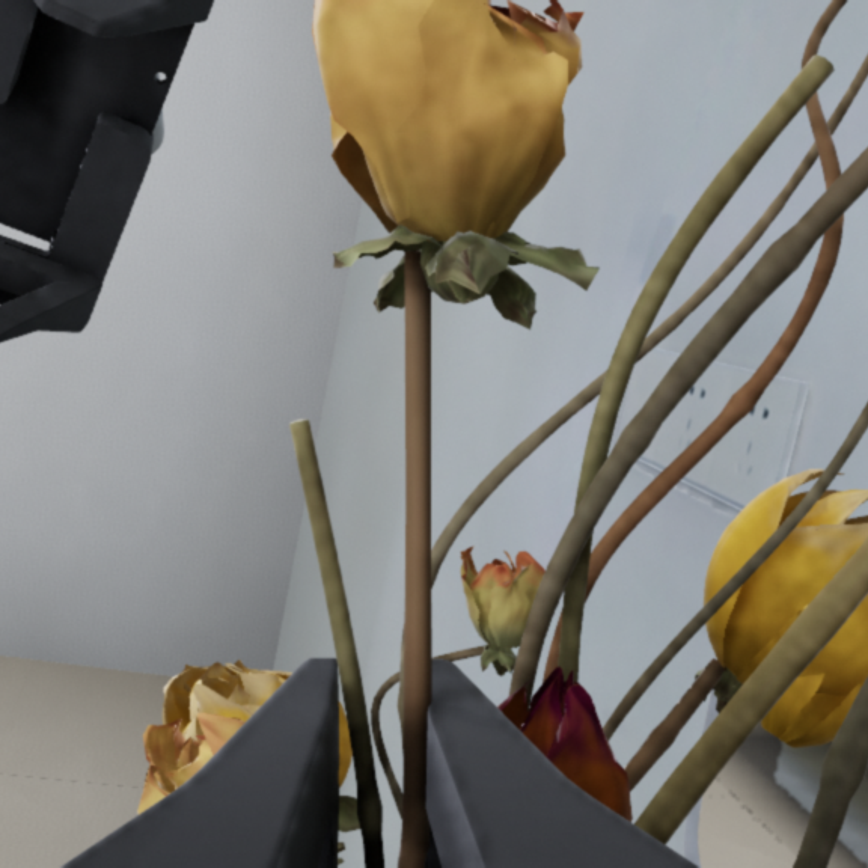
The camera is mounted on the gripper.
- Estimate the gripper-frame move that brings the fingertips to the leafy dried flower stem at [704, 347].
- right: 3.4 cm, up: 3.0 cm, forward: 2.0 cm
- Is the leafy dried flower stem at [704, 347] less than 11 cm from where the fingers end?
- yes
